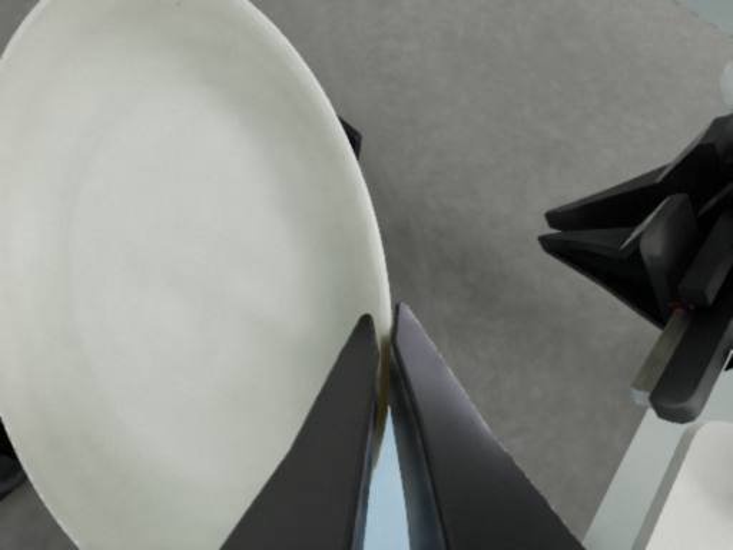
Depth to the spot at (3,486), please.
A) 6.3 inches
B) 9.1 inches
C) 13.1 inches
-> B
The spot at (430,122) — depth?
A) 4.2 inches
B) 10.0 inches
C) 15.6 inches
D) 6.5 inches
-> C
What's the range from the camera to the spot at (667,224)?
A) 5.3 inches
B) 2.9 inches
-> A
